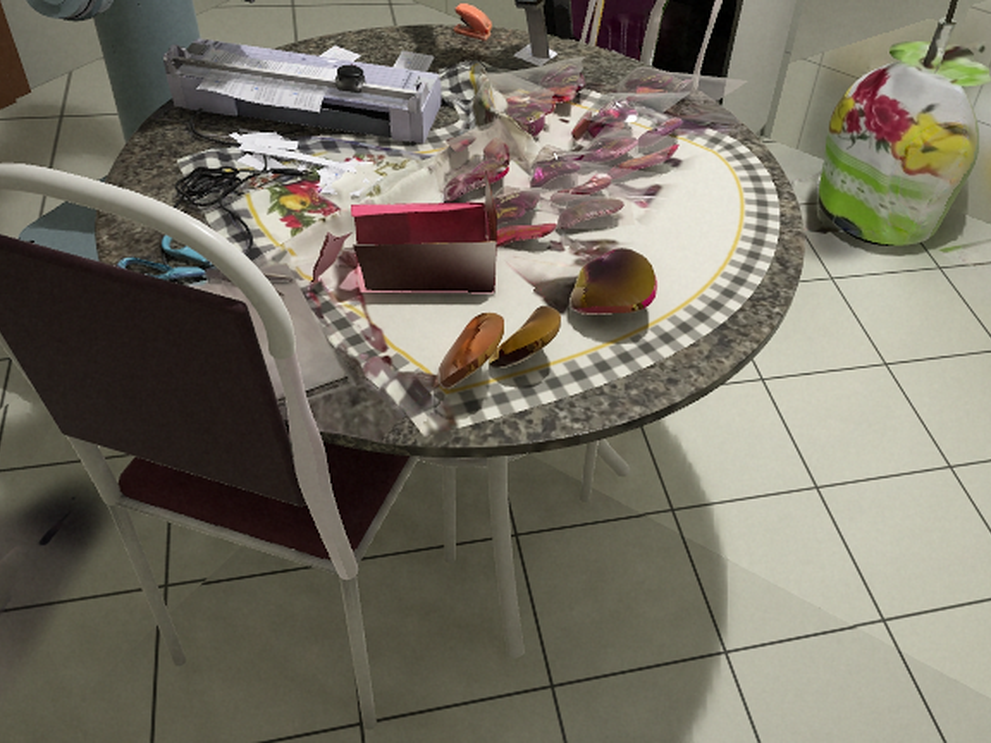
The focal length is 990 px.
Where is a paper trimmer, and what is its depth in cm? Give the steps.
Position in the image: (382, 104)
Edge pixels: (165, 69), (438, 110)
Size in the image = √((438 - 165)² + (110 - 69)²) = 276 px
Physical size ≈ 40.1 cm
Depth = focal length × physical size / size in the image = 990 × 40.1 / 276 = 143.8 cm
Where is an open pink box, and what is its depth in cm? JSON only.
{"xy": [387, 260], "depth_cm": 123.4}
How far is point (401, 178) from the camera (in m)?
1.429
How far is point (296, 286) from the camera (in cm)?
125.8
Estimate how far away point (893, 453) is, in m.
2.232
